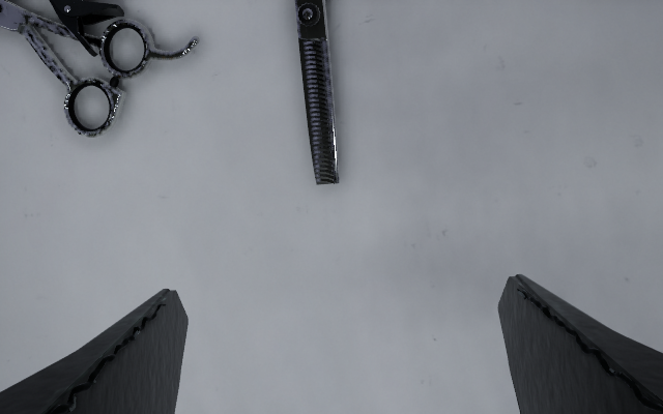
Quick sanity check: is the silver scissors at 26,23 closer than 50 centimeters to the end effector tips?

yes

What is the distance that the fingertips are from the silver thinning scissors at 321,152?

That's about 18 centimeters.

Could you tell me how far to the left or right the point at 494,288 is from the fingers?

7 centimeters to the right to line up with the point at 494,288.

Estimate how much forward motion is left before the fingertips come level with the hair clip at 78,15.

I'd say 20 centimeters.

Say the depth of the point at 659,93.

The point at 659,93 sits about 29 centimeters away.

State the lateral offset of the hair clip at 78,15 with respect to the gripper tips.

11 centimeters to the left to line up with the hair clip at 78,15.

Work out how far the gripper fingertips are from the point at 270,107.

The fingertips are 19 centimeters from the point at 270,107.

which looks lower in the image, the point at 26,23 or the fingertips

The fingertips are lower in the image.

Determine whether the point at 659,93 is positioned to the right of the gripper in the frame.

yes

